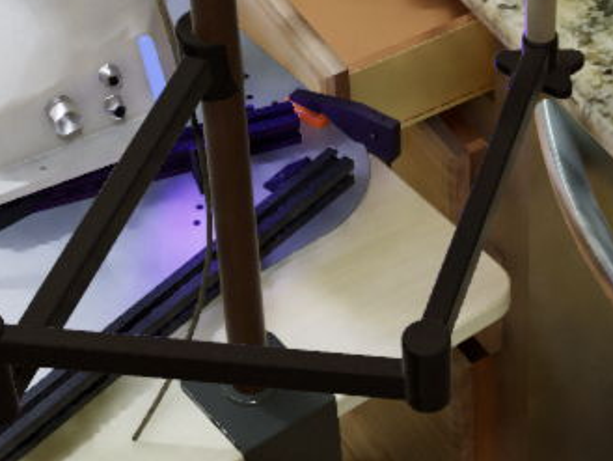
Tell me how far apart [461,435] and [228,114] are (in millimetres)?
1019

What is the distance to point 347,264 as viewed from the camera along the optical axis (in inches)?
64.48

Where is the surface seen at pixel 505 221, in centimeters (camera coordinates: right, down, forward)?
(18.6, -0.9, 212.1)

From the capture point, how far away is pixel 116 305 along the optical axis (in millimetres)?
1614

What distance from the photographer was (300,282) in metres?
1.628

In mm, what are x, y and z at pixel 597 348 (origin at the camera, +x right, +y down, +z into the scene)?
(258, 104, 2015)

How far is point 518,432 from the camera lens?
7.578 feet

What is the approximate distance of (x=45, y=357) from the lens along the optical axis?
112.6 centimetres

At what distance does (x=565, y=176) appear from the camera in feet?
6.081

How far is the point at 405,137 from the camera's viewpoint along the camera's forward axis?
6.945 feet

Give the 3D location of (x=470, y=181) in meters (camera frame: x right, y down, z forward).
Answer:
(0.152, -0.045, 2.106)

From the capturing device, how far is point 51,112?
1.624 metres

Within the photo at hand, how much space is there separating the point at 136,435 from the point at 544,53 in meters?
0.459

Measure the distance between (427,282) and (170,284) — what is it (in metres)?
0.184

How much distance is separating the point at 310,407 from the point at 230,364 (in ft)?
1.441

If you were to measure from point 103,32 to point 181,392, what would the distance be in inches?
10.44

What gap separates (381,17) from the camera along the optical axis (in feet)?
6.917

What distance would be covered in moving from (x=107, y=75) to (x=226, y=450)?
0.291 meters
